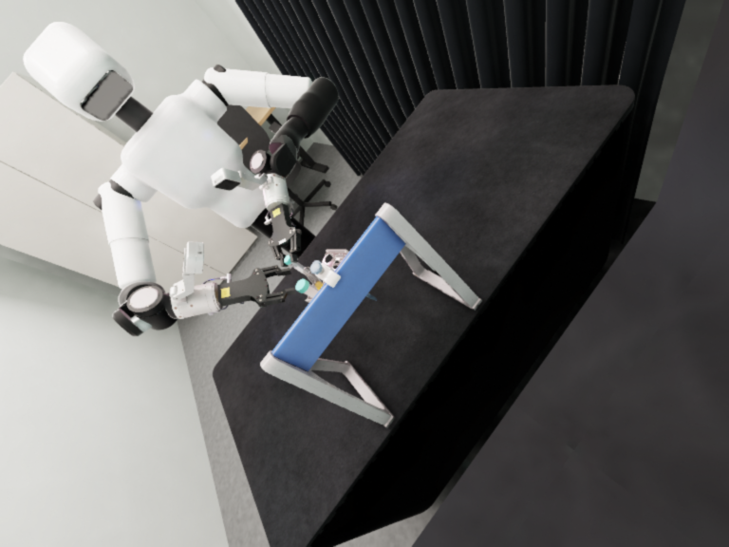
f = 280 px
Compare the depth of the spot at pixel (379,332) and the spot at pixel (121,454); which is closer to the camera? spot at pixel (379,332)
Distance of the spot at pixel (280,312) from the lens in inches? 34.4
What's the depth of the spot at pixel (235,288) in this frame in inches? 22.8
